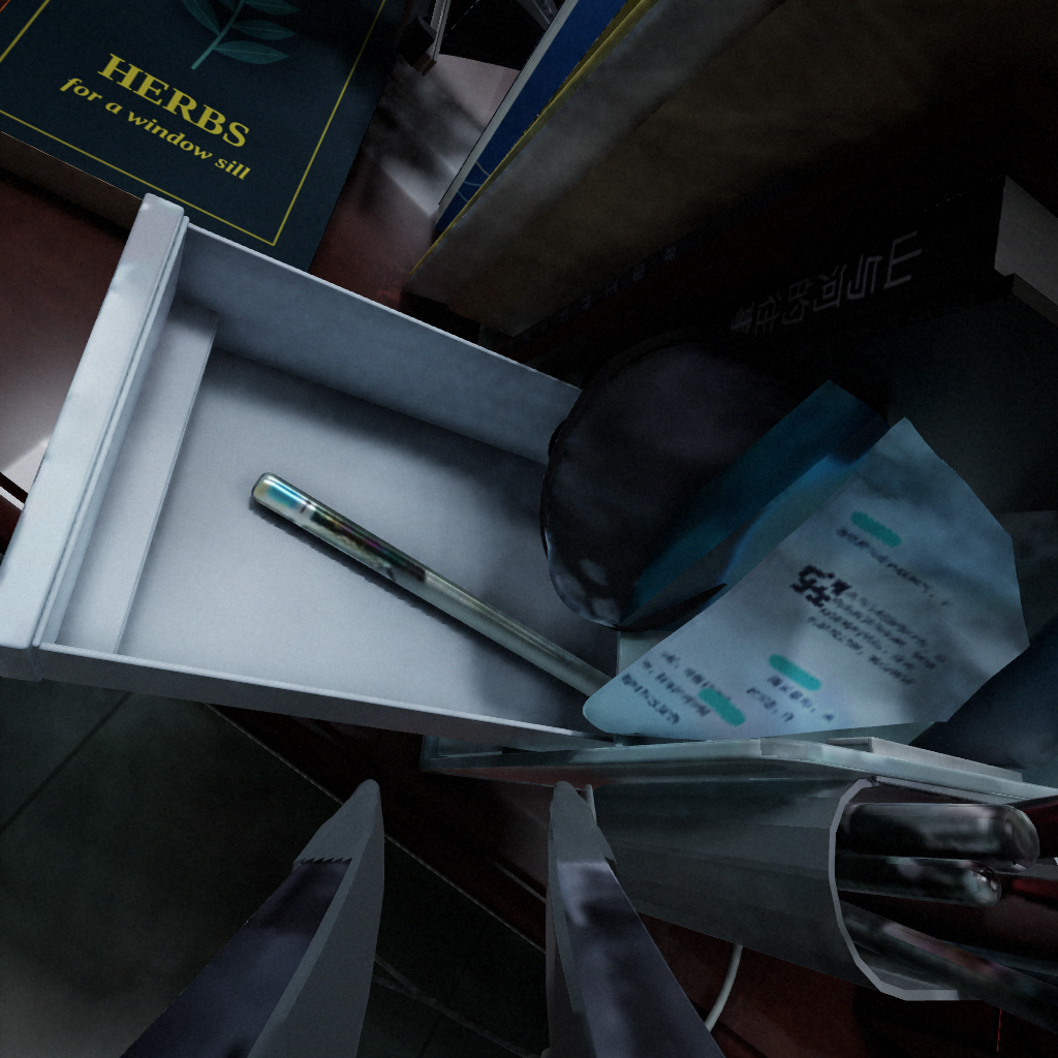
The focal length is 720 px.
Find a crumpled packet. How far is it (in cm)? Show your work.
Location: (895, 558)
Endpoints: (820, 731), (851, 393)
Size in pixels = √((851 - 820)² + (731 - 393)²) = 339 px
Actual size ≈ 8.6 cm
Distance = focal length × actual size / size in pixels = 720 × 8.6 / 339 = 18.3 cm
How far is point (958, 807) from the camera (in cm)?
13.1
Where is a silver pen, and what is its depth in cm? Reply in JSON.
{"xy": [436, 589], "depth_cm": 23.1}
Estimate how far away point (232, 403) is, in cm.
22.5
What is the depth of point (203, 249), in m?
0.19
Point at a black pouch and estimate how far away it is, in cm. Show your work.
Location: (703, 384)
Endpoints: (588, 619), (722, 329)
Size in pixels = √((722 - 588)² + (619 - 329)²) = 319 px
Actual size ≈ 9.2 cm
Distance = focal length × actual size / size in pixels = 720 × 9.2 / 319 = 20.8 cm
